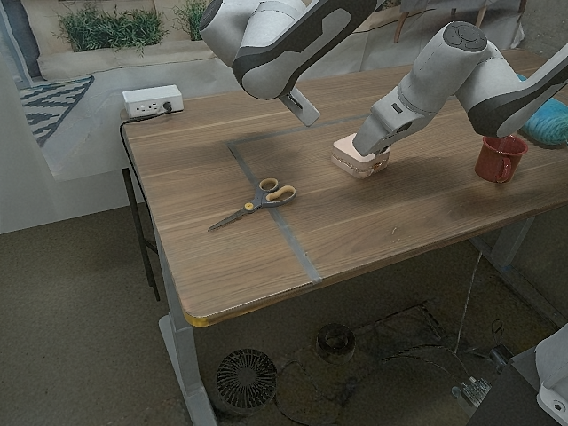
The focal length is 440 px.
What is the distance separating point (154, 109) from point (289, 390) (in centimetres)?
100.8

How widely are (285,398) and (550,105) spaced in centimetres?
116.8

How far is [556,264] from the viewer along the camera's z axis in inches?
68.70

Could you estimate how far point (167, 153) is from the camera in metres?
1.007

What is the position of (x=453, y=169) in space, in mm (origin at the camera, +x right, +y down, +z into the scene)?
(386, -98, 1006)

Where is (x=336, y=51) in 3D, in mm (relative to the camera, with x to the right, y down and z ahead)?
(160, -489, 1337)

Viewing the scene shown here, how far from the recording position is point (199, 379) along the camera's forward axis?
4.575 feet

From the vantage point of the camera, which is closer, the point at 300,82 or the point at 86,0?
the point at 86,0

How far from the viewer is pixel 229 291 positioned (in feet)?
2.319

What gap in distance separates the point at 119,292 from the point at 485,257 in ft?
5.292

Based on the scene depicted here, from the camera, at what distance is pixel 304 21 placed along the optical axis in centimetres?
57.9

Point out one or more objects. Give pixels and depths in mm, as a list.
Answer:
- scissors [261, 198]: 869 mm
- floor fan [253, 390]: 1409 mm
- red cup [500, 155]: 929 mm

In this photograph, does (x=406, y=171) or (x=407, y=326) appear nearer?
(x=406, y=171)

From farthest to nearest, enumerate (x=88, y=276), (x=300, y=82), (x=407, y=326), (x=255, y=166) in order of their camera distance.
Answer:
1. (x=88, y=276)
2. (x=407, y=326)
3. (x=300, y=82)
4. (x=255, y=166)

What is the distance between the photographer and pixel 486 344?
1.674m

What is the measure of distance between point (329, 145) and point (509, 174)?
404 mm

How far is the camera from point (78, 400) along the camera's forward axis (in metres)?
1.443

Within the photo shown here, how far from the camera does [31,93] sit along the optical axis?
3.525 feet
